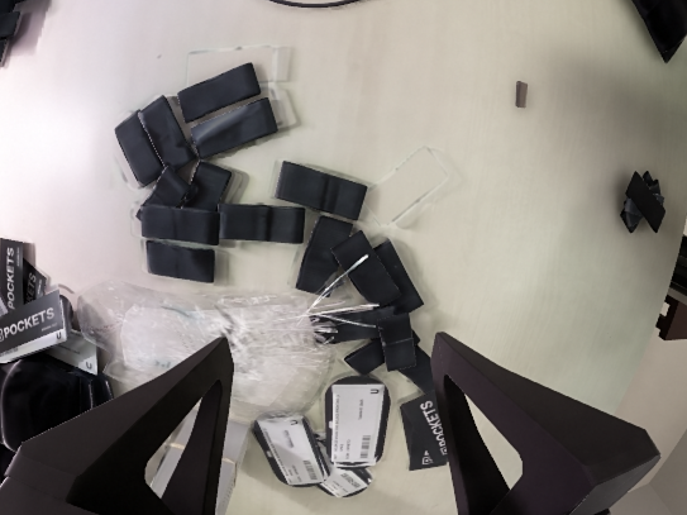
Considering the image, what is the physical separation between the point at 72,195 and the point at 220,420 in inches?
9.67

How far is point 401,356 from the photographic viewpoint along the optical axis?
25.5 centimetres

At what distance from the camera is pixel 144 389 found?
2.56 inches

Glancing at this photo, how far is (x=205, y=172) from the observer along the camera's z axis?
0.707 ft

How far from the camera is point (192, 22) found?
189mm

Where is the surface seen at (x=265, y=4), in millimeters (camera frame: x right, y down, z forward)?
(-53, -175, 189)

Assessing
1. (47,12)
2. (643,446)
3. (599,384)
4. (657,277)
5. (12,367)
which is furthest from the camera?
(599,384)

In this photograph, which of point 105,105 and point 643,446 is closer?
point 643,446

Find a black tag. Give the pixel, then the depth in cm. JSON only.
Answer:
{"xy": [12, 248], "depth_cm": 21.7}

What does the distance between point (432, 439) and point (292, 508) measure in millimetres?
191

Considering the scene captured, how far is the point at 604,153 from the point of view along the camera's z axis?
0.23 meters

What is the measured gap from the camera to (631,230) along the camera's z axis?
0.24m

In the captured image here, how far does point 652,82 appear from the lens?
8.03 inches

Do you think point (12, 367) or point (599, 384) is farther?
point (599, 384)

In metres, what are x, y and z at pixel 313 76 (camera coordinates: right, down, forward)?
(-0.020, -0.120, 0.207)

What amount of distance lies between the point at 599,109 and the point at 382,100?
18.8cm

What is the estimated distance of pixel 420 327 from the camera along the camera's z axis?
261mm

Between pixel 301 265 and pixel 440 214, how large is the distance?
0.341 ft
